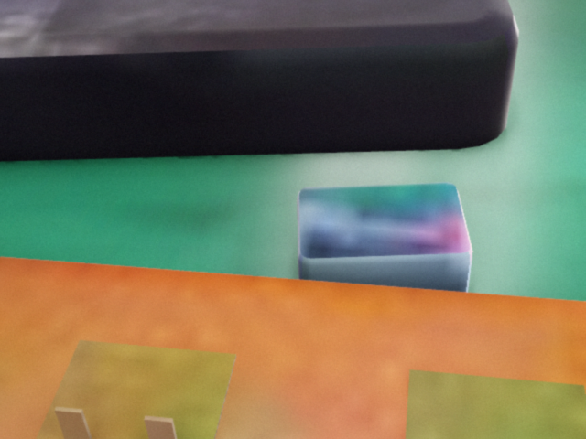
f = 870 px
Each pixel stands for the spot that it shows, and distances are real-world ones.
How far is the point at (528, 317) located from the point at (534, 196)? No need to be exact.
0.10 m

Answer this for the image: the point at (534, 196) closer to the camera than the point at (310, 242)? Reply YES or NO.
NO

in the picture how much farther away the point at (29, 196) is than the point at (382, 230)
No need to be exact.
0.06 m

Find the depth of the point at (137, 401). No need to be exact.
0.20 m

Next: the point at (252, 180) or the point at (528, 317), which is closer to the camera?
the point at (528, 317)

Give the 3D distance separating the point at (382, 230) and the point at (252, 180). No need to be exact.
0.07 m

